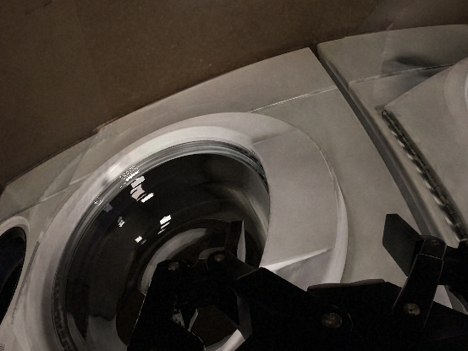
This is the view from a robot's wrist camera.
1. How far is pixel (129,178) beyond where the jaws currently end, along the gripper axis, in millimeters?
325 millimeters.
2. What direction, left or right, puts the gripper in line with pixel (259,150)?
Left.
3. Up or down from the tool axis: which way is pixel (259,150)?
Up.
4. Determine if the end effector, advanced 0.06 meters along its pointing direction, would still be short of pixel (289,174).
Yes.
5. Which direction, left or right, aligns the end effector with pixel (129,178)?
Left.
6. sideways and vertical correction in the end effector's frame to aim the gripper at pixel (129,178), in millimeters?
Left: 287 millimeters, down: 58 millimeters.
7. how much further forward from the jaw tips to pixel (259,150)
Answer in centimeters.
18.3 centimeters.
